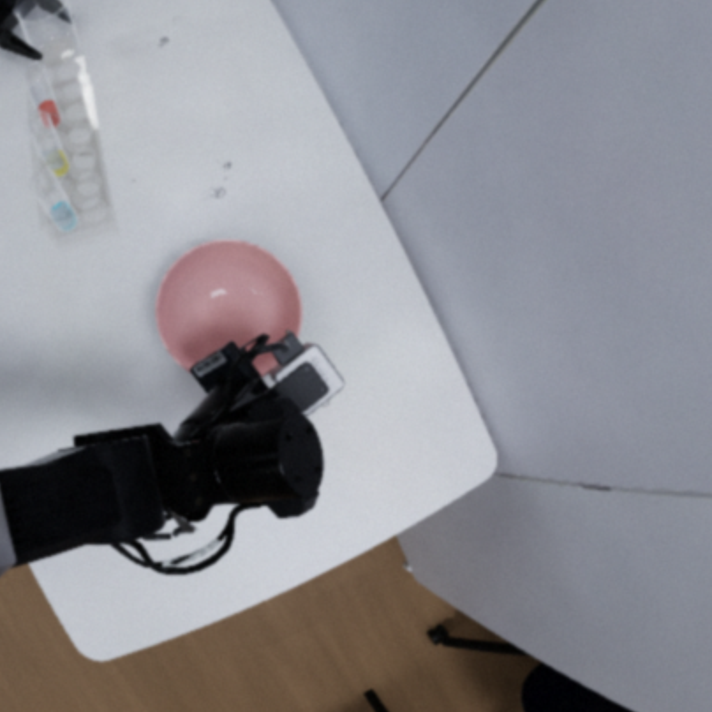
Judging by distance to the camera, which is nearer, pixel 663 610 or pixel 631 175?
pixel 631 175

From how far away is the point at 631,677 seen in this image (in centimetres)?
49.2

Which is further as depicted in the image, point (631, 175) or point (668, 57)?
point (631, 175)

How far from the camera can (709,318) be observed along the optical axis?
280mm

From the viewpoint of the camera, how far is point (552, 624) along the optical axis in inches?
25.52

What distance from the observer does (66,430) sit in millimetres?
478

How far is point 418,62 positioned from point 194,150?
30.1cm

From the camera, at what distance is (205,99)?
0.57m

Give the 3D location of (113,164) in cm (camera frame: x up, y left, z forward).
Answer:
(23.1, 30.1, 52.8)

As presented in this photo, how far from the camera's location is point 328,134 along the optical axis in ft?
2.01

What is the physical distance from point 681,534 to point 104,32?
93.2 cm

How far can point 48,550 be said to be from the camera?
0.20 metres

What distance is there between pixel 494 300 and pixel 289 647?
1.13 metres

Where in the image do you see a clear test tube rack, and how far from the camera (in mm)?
(78, 97), 455 mm

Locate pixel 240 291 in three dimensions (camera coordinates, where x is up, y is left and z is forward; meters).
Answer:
(0.072, 0.130, 0.545)

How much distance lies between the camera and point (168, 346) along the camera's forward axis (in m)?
0.46

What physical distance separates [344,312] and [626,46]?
420 mm

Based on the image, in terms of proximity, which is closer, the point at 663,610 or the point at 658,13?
the point at 658,13
